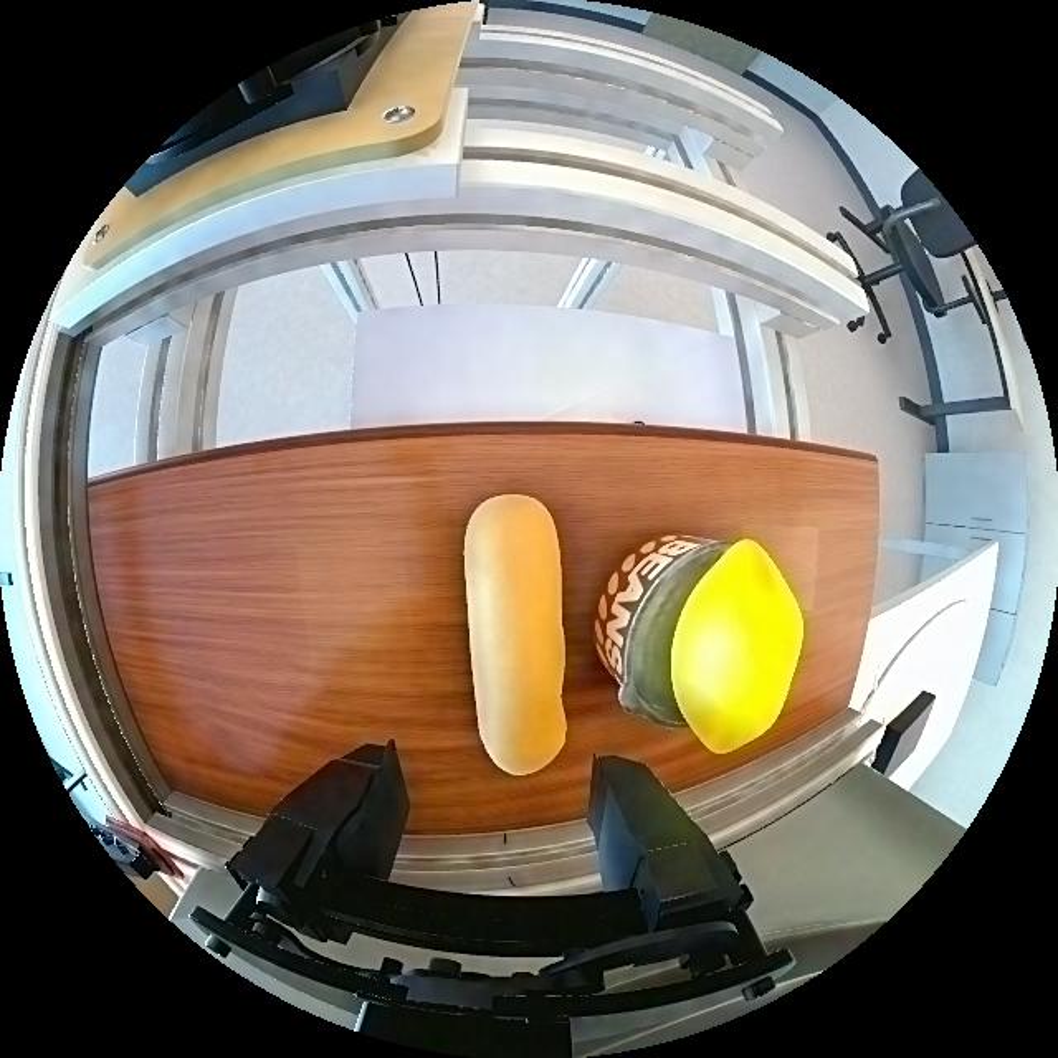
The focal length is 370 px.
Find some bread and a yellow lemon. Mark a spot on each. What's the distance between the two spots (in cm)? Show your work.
Bread: pixel (506, 599), depth ≈ 9.1 cm
Yellow lemon: pixel (726, 701), depth ≈ 7.5 cm
Offset across the image ≈ 6.0 cm
Depth offset = 9.1 - 7.5 = 1.6 cm
Straight-line distance = √(offset across the image² + depth offset²) = √(6.0² + 1.6²) = 6.2 cm
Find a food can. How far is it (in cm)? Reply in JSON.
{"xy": [648, 562], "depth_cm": 11.2}
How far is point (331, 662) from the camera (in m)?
0.12
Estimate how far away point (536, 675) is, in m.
0.10
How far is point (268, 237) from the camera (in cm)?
7.3
